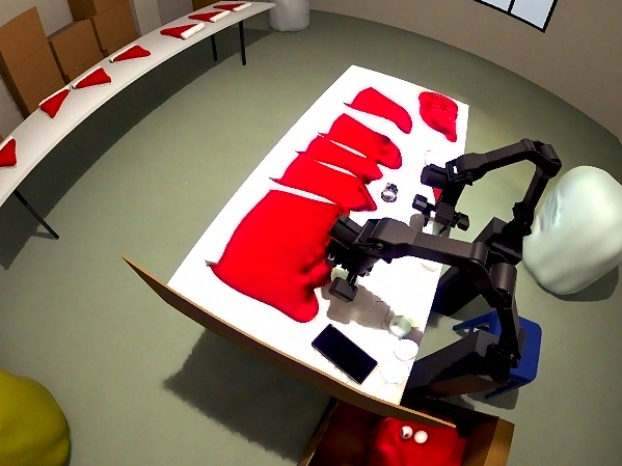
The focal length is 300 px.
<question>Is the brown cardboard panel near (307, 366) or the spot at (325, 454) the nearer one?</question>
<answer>The brown cardboard panel near (307, 366)</answer>
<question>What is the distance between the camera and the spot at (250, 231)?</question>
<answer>85.8 cm</answer>
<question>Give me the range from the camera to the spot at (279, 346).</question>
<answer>71.1 cm</answer>
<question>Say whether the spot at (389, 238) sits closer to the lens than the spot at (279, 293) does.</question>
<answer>Yes</answer>
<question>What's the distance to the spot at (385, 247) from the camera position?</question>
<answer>55.5 cm</answer>
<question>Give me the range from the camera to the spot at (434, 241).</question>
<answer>51.4 cm</answer>
